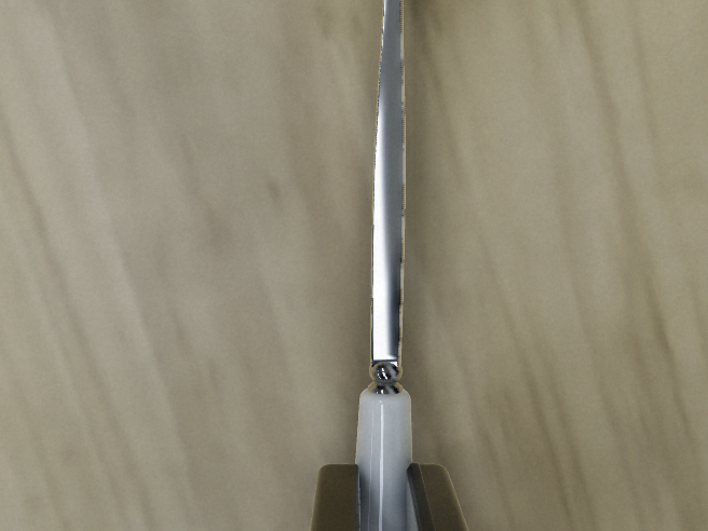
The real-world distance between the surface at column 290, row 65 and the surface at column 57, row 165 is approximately 5.1 centimetres.
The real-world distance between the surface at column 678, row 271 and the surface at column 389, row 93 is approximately 7.2 centimetres.
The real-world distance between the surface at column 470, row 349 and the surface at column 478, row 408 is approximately 1.2 centimetres.
